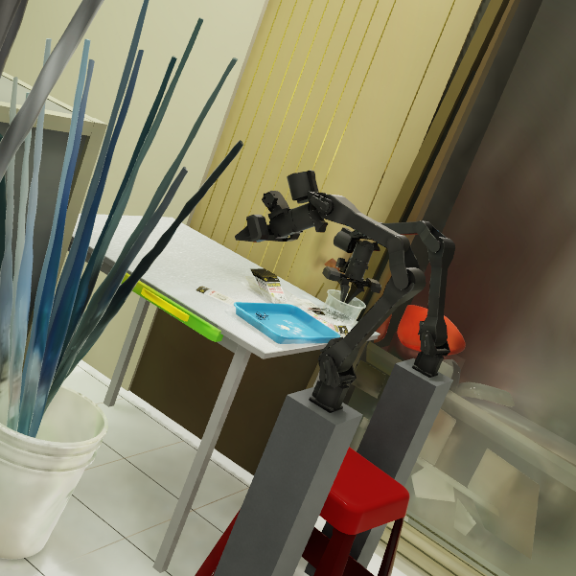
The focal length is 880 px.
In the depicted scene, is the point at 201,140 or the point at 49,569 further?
the point at 201,140

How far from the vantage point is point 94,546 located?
8.188ft

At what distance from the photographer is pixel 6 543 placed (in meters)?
2.282

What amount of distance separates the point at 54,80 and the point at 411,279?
89.0cm

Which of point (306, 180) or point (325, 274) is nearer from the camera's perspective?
point (306, 180)

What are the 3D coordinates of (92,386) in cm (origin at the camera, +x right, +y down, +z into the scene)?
(-76.0, 38.4, 343.3)

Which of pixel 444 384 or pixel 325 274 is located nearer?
pixel 444 384

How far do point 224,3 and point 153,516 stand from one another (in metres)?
1.806

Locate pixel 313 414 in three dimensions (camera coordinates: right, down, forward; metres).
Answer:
(0.059, 0.288, 2.004)

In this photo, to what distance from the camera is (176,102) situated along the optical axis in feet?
10.900

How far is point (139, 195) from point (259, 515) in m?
1.694

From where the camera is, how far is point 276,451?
6.758 ft

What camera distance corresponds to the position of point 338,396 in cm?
203.0

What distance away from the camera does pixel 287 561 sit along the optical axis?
6.977 ft

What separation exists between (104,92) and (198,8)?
20.99 inches

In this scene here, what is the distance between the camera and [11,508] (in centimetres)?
223.4

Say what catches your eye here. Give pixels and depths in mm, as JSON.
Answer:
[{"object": "blue plastic tray", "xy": [311, 330], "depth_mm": 2561}, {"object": "clear plastic jar", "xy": [333, 303], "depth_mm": 2739}]

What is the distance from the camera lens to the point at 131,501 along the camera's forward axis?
278.0 centimetres
